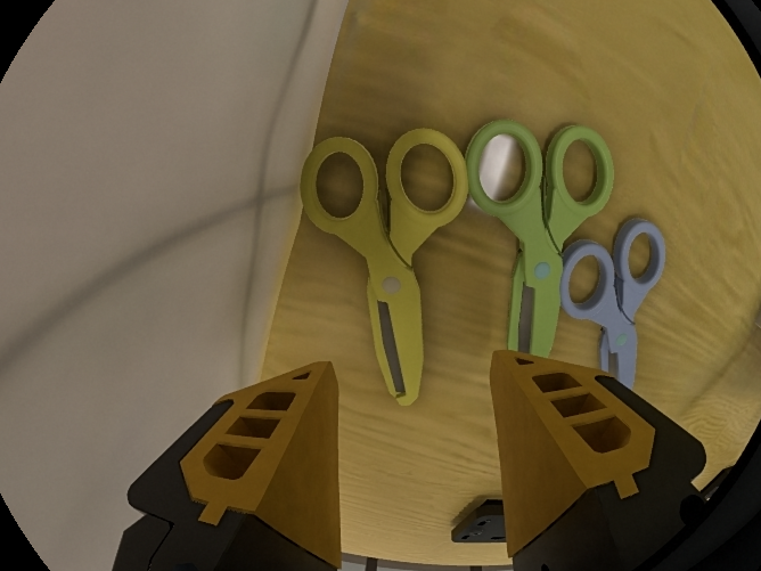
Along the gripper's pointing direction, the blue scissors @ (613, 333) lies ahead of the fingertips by 1 inch.
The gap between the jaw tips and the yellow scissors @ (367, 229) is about 2 inches.
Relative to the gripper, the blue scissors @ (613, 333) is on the right.
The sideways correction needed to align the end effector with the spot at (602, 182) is 3 inches right.
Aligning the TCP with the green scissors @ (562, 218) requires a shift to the right.
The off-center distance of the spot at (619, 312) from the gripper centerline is 4 inches right.
